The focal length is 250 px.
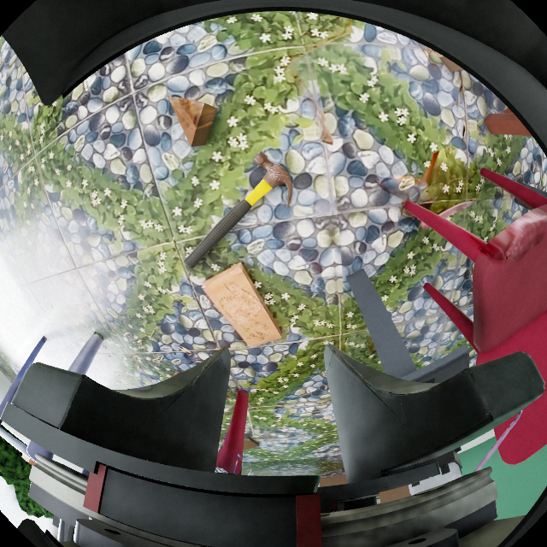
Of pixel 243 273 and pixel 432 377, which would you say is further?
pixel 243 273

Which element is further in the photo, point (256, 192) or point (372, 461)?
point (256, 192)

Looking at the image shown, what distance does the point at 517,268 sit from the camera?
0.926 ft

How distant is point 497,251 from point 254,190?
18.80 inches

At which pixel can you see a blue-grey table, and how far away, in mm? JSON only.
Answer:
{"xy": [87, 358], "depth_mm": 692}

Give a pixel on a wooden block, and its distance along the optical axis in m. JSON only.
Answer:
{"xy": [196, 114], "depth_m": 0.360}

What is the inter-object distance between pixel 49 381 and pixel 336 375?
4.49 inches

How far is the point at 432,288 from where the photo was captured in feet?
2.02

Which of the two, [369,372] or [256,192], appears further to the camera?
[256,192]

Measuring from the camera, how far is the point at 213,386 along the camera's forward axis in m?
0.10

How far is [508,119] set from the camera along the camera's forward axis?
0.31m

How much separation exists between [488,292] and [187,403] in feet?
1.46

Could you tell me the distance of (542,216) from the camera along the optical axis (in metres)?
0.24

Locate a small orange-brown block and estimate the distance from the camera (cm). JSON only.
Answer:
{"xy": [247, 318], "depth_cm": 68.6}

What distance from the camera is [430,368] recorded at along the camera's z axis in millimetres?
302

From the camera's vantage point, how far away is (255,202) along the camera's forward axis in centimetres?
52.5

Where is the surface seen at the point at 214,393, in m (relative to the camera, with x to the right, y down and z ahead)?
(-0.028, 0.056, 0.106)

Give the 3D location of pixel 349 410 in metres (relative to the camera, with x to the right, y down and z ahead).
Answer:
(0.032, 0.057, 0.090)

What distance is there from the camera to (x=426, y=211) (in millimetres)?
455

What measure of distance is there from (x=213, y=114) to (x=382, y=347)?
0.56 meters
